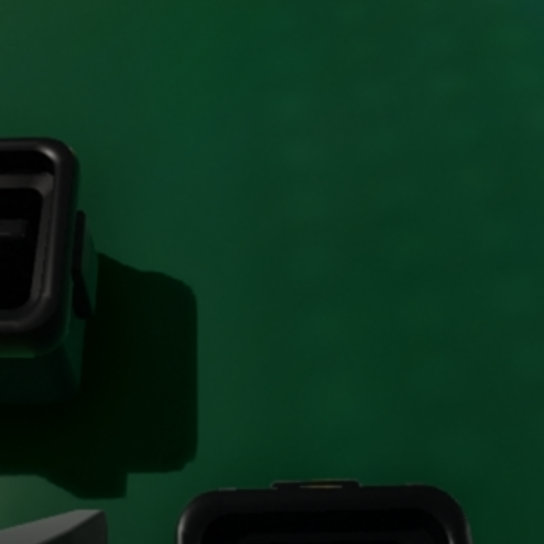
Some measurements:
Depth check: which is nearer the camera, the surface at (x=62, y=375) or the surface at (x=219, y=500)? The surface at (x=219, y=500)
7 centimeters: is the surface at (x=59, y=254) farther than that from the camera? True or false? True
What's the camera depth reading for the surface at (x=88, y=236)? 10.0 centimeters
